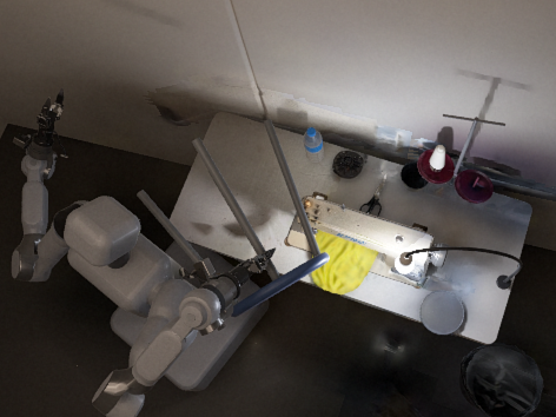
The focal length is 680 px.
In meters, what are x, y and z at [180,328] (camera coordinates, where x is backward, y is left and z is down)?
(-1.617, 0.225, 0.278)

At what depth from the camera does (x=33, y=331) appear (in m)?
3.228

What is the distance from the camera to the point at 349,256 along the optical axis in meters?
2.358

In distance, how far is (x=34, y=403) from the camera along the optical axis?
313.5 cm

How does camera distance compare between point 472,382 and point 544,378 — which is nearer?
point 472,382

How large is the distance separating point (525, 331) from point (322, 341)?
89.8 cm

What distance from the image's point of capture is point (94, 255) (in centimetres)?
171.1

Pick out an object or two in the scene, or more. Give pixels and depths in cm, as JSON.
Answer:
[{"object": "stool", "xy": [243, 305], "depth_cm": 184.2}, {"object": "clear water bottle", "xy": [317, 153], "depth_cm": 238.4}]

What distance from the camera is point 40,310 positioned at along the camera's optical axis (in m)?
3.252

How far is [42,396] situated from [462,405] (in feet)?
6.063

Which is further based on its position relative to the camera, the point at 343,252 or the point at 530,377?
the point at 530,377

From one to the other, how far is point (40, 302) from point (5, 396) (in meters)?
0.434

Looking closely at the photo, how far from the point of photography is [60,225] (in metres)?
2.102

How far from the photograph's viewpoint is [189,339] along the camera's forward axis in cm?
165.3

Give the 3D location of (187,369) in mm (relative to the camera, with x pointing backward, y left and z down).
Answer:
(-2831, 365, 654)

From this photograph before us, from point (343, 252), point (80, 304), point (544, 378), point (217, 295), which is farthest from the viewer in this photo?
point (80, 304)

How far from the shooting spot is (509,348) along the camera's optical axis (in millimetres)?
2716

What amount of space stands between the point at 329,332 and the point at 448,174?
3.572 feet
